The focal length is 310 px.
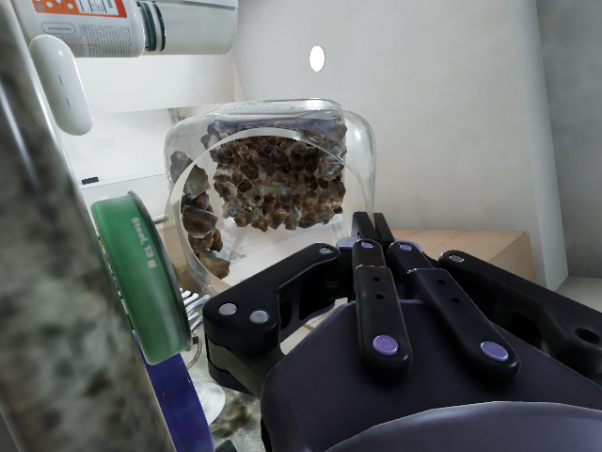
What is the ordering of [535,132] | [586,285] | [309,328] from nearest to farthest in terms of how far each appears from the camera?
[309,328], [535,132], [586,285]

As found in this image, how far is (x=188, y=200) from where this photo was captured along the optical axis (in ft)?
0.612

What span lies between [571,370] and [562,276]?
6.019 ft

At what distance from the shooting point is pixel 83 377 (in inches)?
3.20

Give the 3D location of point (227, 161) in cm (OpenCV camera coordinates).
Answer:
(-6.1, -5.3, 25.3)

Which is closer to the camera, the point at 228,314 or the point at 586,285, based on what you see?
the point at 228,314

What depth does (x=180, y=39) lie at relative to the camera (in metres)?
0.468

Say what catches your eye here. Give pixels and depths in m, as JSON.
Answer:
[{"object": "jagged chunk", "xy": [198, 181], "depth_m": 0.172}]

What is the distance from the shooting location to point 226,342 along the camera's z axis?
0.087 metres

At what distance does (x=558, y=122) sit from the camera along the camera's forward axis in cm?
138.0

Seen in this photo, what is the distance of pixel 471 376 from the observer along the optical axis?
7.4 cm

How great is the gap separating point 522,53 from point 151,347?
1.651m

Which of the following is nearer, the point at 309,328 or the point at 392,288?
the point at 392,288

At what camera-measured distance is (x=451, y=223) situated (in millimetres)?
1644

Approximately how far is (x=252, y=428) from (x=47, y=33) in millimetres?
1163

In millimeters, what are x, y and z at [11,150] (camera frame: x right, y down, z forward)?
(-70, -18, 75)

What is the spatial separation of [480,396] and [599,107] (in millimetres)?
1758

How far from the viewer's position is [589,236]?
4.630 feet
